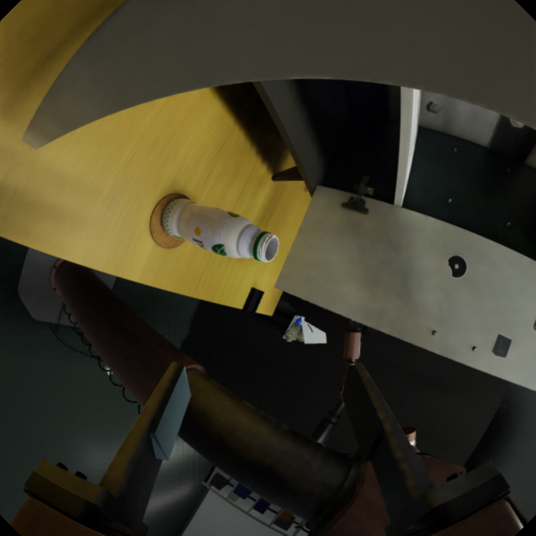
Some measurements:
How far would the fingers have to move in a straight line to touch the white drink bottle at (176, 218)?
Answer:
Around 32.4 centimetres
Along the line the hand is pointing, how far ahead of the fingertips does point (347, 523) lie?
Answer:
Around 1.3 centimetres
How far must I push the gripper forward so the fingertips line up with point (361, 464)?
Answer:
Around 12.8 centimetres
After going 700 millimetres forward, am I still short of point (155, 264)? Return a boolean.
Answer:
False
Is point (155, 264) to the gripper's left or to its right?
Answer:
Left
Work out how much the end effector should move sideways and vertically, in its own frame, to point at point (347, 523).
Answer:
11.6 centimetres right / 32.7 centimetres down
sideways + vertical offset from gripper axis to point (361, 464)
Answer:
16.6 centimetres right / 34.0 centimetres down
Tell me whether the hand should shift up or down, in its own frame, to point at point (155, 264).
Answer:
Down
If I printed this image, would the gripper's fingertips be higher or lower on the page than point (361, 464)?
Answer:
Higher
